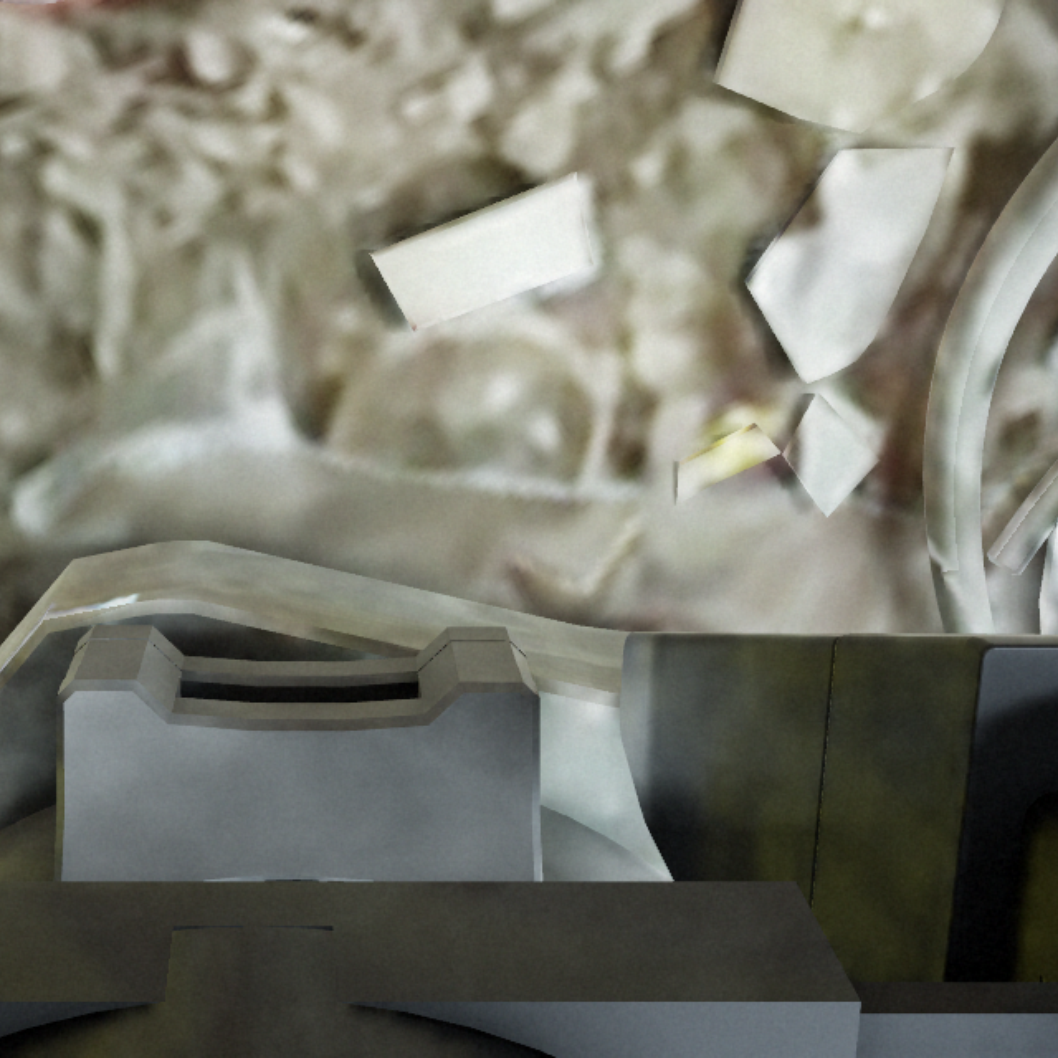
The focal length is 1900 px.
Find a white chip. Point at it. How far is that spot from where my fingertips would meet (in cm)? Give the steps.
Where the fingertips would meet: at (271, 672), depth ≈ 18.3 cm
White chip: at (496, 243), depth ≈ 22.3 cm
Forward = object depth - fingertip depth = 22.3 - 18.3 = 4.0 cm
Right of the fingertips ≈ 2.6 cm
Down from the fingertips ≈ -4.7 cm
Total distance = √(forward² + right² + down²) = √(4.0² + 2.6² + (-4.7)²) = 6.7 cm
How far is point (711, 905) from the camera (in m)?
0.082
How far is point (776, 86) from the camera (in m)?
0.219
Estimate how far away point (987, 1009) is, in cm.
9.5
